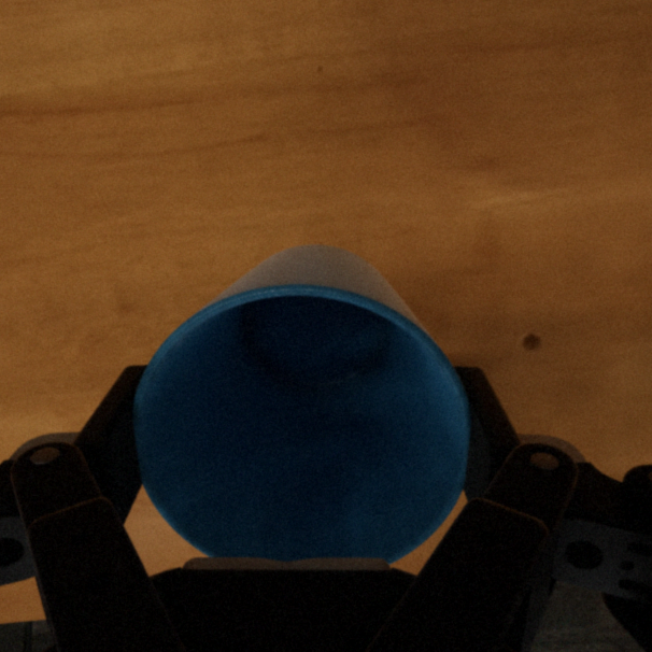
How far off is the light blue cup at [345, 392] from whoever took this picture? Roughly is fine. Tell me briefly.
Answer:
It's 0.21 metres away.
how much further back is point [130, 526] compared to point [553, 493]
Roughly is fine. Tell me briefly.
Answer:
By about 0.25 metres.
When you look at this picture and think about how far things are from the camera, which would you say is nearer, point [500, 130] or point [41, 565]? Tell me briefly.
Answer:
Point [41, 565] is the nearer one.
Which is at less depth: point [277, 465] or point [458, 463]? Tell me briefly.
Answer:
It looks like point [458, 463] is nearer.
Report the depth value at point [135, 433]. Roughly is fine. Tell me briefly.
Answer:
Around 0.13 metres.
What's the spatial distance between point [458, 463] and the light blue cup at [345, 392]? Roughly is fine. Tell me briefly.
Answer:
Looks like 0.08 metres.
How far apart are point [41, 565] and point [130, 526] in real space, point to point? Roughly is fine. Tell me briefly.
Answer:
Looks like 0.29 metres.
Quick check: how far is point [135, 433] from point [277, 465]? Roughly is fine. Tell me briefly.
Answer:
Somewhere around 0.06 metres.
